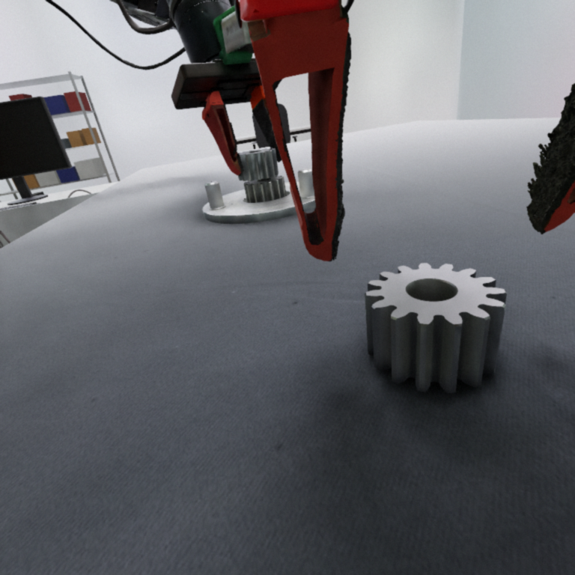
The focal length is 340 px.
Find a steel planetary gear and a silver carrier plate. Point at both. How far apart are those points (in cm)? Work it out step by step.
Steel planetary gear: at (263, 165), depth: about 33.8 cm
Silver carrier plate: at (224, 214), depth: about 32.2 cm
Gap across the image: about 6.2 cm
Depth gap = 33.8 - 32.2 = 1.6 cm
Total distance = sqrt(gap across the image^2 + depth gap^2) = sqrt(6.2^2 + 1.6^2) = 6.4 cm
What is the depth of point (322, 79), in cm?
6.3
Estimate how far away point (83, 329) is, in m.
0.177
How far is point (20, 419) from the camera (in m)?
0.123
